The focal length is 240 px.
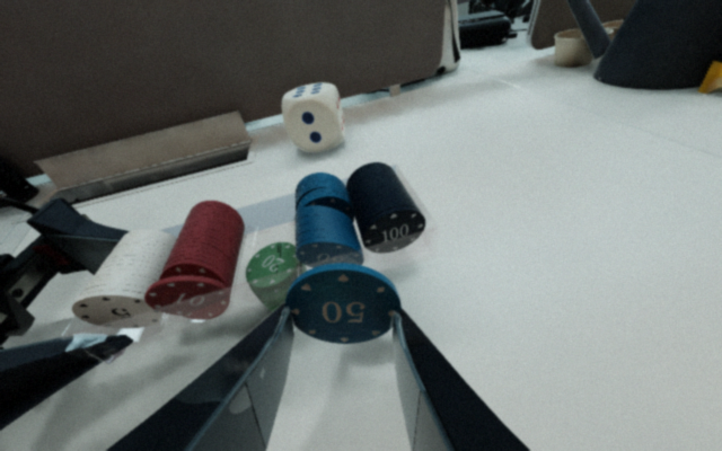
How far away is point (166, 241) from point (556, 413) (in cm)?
25.0

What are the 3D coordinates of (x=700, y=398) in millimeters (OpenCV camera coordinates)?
(174, 89, 122)

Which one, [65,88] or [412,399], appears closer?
[412,399]

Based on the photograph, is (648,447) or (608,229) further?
(608,229)

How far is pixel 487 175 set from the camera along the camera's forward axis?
10.94 inches

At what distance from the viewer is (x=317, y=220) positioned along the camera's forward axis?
0.133m

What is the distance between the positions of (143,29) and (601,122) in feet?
2.239

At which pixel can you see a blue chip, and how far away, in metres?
(368, 315), 0.081 metres

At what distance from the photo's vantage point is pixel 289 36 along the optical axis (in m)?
0.417

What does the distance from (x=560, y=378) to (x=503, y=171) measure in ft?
0.695

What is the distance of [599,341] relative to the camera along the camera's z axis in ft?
0.482

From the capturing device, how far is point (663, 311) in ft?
0.499

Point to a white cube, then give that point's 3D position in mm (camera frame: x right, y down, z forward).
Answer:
[317,109], at (-62, -165, 340)

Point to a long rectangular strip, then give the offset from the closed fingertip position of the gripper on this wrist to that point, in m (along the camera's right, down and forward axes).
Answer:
(134, 147), offset (-0.413, -0.178, 0.358)

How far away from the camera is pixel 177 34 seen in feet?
1.260

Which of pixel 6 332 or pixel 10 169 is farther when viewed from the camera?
pixel 10 169

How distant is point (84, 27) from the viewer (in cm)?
35.7

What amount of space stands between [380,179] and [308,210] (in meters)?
0.048

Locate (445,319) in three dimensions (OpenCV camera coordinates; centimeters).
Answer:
(6.0, 6.7, 17.1)

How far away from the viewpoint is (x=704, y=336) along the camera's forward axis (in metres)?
0.140
